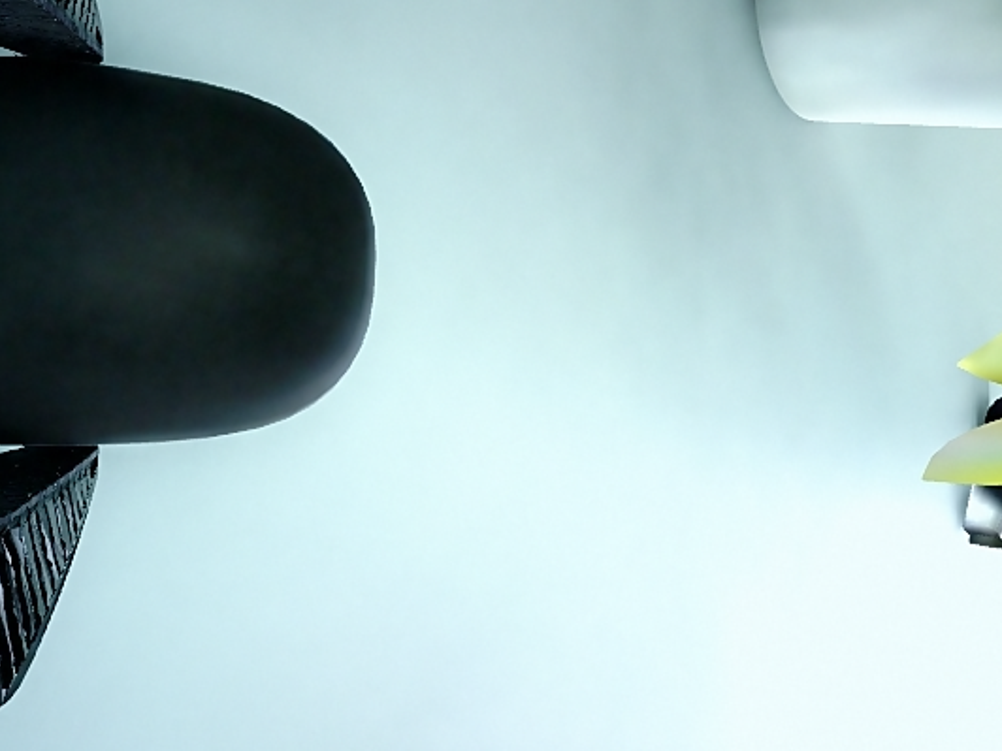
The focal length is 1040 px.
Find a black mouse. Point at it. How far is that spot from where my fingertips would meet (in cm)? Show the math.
Where the fingertips would meet: pixel (96, 254), depth ≈ 19.7 cm
Black mouse: pixel (63, 181), depth ≈ 16.5 cm
Forward = object depth - fingertip depth = 16.5 - 19.7 = -3.2 cm
Right of the fingertips ≈ 0.7 cm
Down from the fingertips ≈ -1.0 cm
Straight-line distance = √(forward² + right² + down²) = √((-3.2)² + 0.7² + (-1.0)²) = 3.4 cm
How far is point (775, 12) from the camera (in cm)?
43.8
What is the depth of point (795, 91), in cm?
45.8
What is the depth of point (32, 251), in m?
0.160
